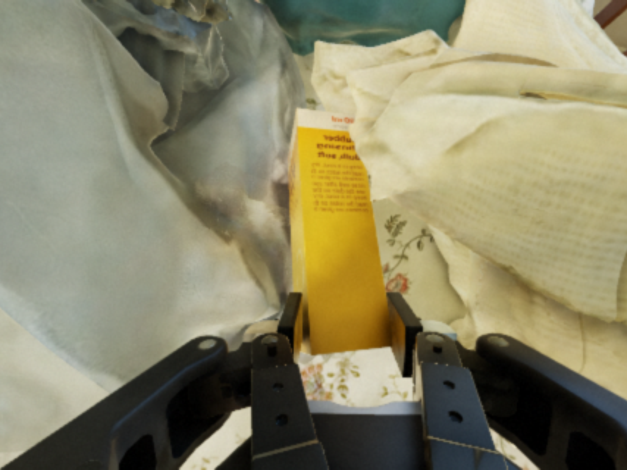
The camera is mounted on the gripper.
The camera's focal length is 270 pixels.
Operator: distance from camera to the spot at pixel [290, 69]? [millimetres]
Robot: 208 millimetres
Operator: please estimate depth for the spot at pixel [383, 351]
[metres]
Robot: 0.251 metres
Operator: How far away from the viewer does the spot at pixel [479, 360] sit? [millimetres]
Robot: 85 millimetres
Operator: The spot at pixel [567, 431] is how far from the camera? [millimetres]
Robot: 62 millimetres
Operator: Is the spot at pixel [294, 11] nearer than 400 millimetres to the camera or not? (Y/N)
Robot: Y
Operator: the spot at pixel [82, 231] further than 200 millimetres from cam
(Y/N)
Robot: N
